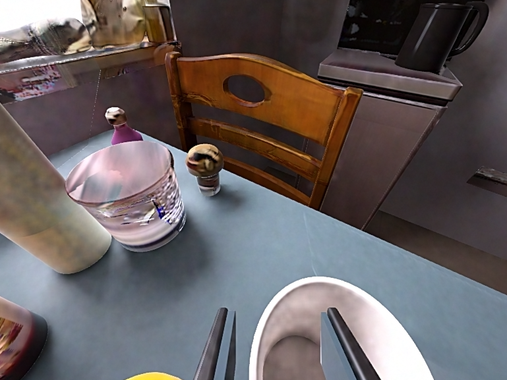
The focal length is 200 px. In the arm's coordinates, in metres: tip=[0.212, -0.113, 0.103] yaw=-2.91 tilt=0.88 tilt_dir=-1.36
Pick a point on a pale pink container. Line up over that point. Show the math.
Pale pink container: at (148, 230)
Spot straight below the gripper: (263, 370)
Error right in the picture ≈ -0.124 m
Error up in the picture ≈ 0.104 m
Picture right, in the arm's axes = (cos(yaw), sin(yaw)) = (cos(-2.91), sin(-2.91)) = (-0.973, -0.230)
Picture up, in the arm's axes = (-sin(yaw), cos(yaw)) = (0.230, -0.973)
Move = error right · picture right + error up · picture up = -0.124 · (-0.973, -0.230) + 0.104 · (0.230, -0.973) = (0.145, -0.073) m
New position = tip + move = (0.212, -0.113) + (0.145, -0.073) = (0.357, -0.186) m
Length of the move = √(0.145² + (-0.073)²) = 0.162 m
Already lined up (within 0.02 m)? 0.162 ≥ 0.02, so no
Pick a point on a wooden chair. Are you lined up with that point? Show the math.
Wooden chair: at (308, 99)
Spot straight below the gripper: (263, 370)
Error right in the picture ≈ 0.078 m
Error up in the picture ≈ 0.316 m
Picture right, in the arm's axes = (cos(yaw), sin(yaw)) = (cos(-2.91), sin(-2.91)) = (-0.973, -0.230)
Picture up, in the arm's axes = (-sin(yaw), cos(yaw)) = (0.230, -0.973)
Move = error right · picture right + error up · picture up = 0.078 · (-0.973, -0.230) + 0.316 · (0.230, -0.973) = (-0.003, -0.325) m
New position = tip + move = (0.212, -0.113) + (-0.003, -0.325) = (0.209, -0.438) m
Length of the move = √((-0.003)² + (-0.325)²) = 0.325 m
Lined up (within 0.02 m)? 0.325 ≥ 0.02, so no
